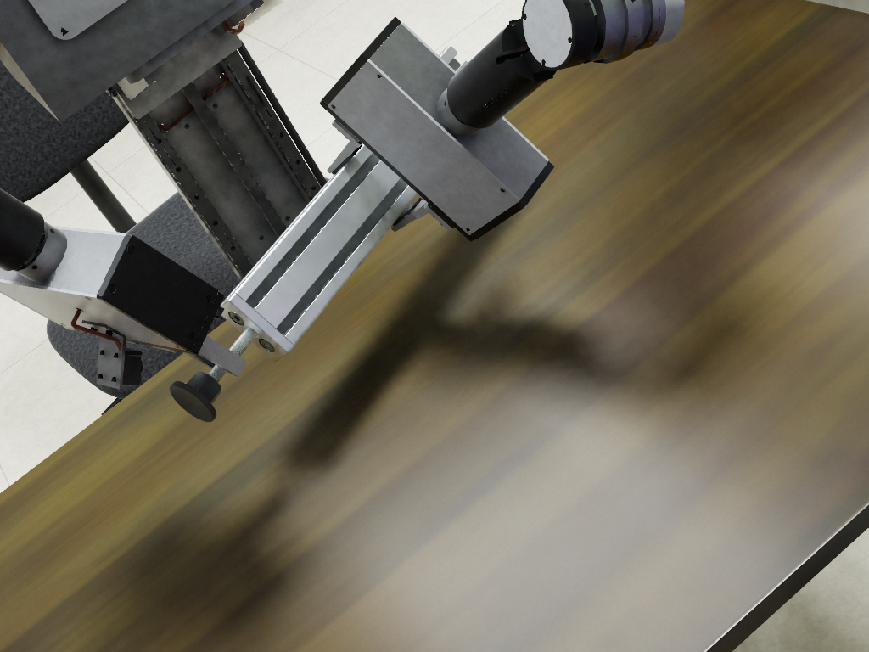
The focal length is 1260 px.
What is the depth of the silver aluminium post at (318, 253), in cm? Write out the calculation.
Physical size ~ 6.1 cm
Edges: (288, 226), (348, 279)
Size in pixels = sqrt((348 - 288)**2 + (279 - 226)**2) = 80 px
Distance = focal length * physical size / size in pixels = 1260 * 6.1 / 80 = 96.1 cm
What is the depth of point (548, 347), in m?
0.987
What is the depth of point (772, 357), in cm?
87.7
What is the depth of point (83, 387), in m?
2.723
